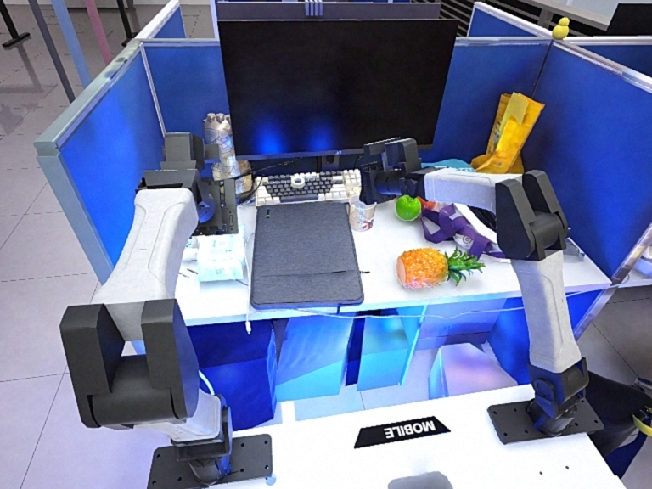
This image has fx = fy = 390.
The distance from the camera to the yellow bag at (504, 148) comes out to 48.2 inches.
The camera depth at the gray bag at (319, 250) is 41.9 inches.
The distance between the lens and the spot at pixel (610, 385) is 45.6 inches.
Looking through the camera, the black monitor at (320, 92) is about 41.2 inches away.
From where the picture was taken, the spot at pixel (633, 98) is about 36.6 inches away.
Looking through the camera, the spot at pixel (362, 326) is about 62.4 inches away.
From the look of it, the spot at pixel (331, 99) is 42.0 inches from the camera.
The photo places the spot at pixel (364, 25) at a depth of 37.9 inches.
